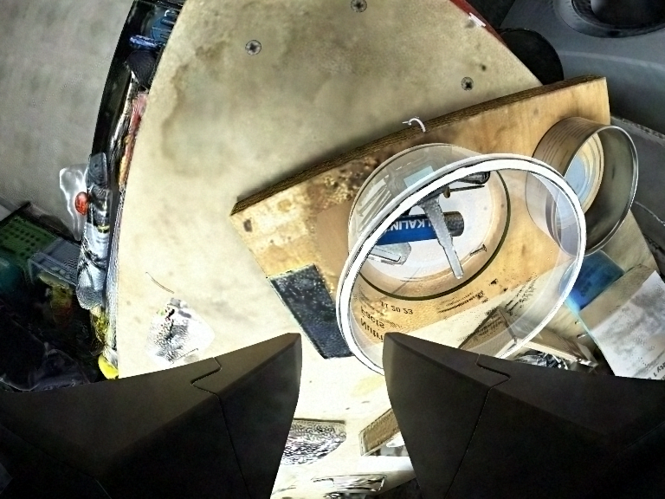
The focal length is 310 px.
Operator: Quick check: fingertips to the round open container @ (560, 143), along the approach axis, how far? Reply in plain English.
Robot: 6.1 centimetres along the approach axis.
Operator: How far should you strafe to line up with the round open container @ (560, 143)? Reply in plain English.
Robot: Around 12.4 centimetres right.
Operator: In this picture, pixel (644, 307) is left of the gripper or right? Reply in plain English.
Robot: Right for pixel (644, 307).
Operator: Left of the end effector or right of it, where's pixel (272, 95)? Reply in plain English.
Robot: My answer: left.
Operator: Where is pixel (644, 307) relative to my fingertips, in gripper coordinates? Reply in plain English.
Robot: The hand-frame displacement from the fingertips to pixel (644, 307) is 23.5 centimetres right, 2.9 centimetres down and 5.1 centimetres forward.
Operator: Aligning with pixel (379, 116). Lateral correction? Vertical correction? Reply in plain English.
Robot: Needs 2.3 centimetres right and 8.2 centimetres up to point at pixel (379, 116).
